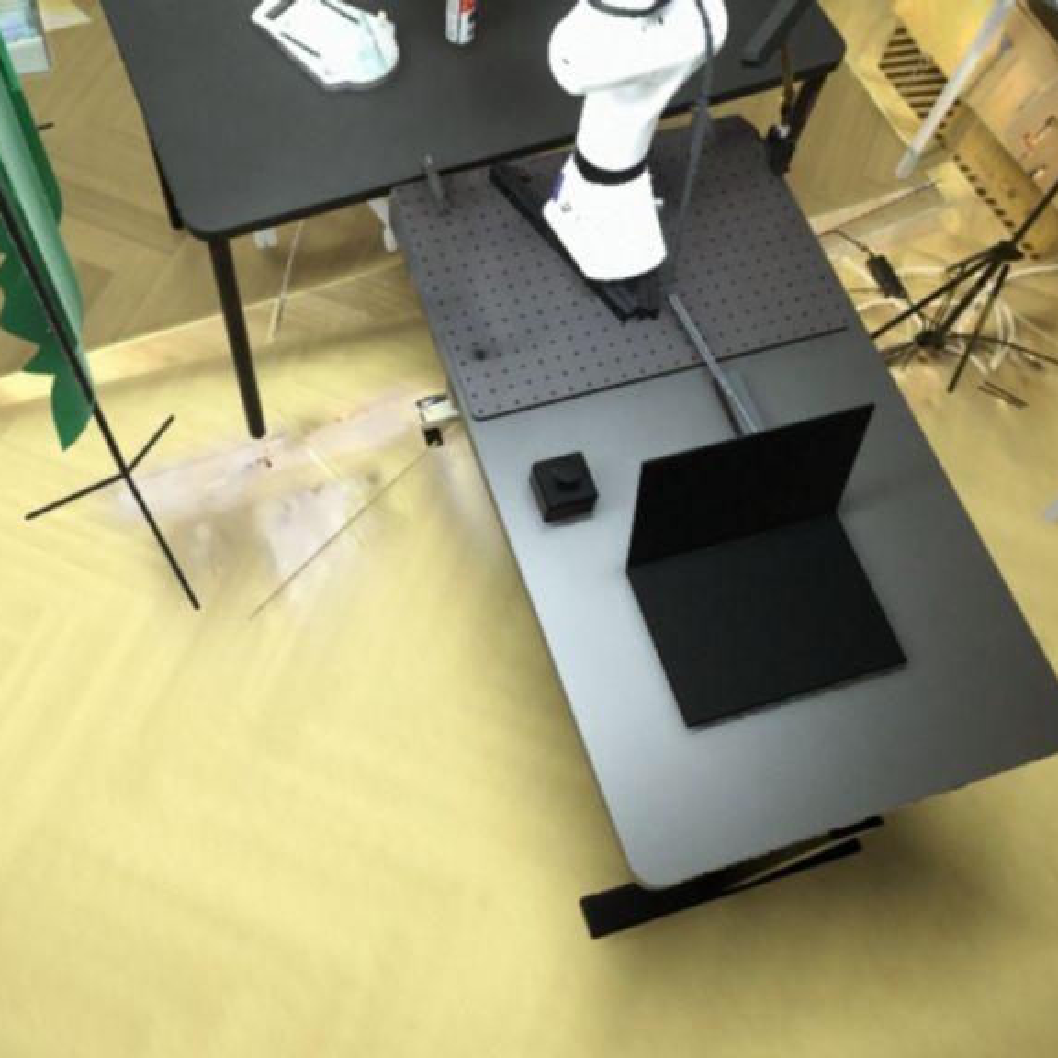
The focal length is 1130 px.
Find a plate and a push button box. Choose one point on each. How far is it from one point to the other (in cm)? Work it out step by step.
Plate: at (331, 57), depth ~ 202.3 cm
Push button box: at (551, 485), depth ~ 164.2 cm
Offset in the image plane ~ 86.5 cm
Depth offset = 202.3 - 164.2 = 38.1 cm
Distance = sqrt(offset in the image plane**2 + depth offset**2) = sqrt(86.5**2 + 38.1**2) = 94.5 cm
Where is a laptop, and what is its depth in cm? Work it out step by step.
Pixel: (766, 504)
Opposite edges: (737, 437), (802, 693)
Span in pixels = sqrt((802 - 737)**2 + (693 - 437)**2) = 264 px
Physical span ~ 38.1 cm
Depth = focal length * physical span / span in pixels = 1130 * 38.1 / 264 = 163.1 cm
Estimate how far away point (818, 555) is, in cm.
166.3
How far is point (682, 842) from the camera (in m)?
1.500
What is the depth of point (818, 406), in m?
1.789
